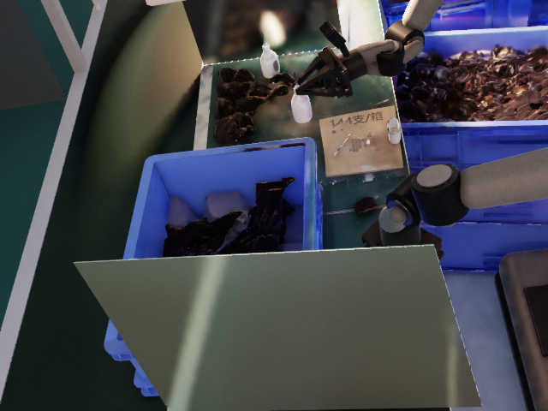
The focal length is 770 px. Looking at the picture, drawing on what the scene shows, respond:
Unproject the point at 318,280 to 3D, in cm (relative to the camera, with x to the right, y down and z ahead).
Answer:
(5.2, 8.8, 91.2)

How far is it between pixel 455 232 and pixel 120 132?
0.980m

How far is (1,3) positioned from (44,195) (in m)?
0.430

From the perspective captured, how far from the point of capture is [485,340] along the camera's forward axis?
2.089m

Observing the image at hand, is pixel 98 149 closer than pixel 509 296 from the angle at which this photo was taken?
Yes

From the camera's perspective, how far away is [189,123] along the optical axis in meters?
1.717

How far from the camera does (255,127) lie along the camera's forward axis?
5.413 ft

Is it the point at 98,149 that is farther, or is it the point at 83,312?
the point at 98,149

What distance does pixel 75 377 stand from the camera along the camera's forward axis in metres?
1.309

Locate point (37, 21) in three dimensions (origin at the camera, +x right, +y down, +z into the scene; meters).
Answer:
(-0.657, -0.510, 2.150)

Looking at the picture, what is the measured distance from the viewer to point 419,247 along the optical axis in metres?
0.846

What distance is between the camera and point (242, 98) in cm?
170.7

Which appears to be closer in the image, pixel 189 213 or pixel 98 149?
pixel 189 213

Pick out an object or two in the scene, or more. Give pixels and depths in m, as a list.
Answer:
- divider panel (304, 302): 0.952 m
- brown cardboard sheet (371, 124): 1.589 m

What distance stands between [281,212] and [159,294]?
0.463 meters

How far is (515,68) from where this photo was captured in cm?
207.2

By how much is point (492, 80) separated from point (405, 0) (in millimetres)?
439

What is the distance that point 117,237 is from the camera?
151.7 centimetres
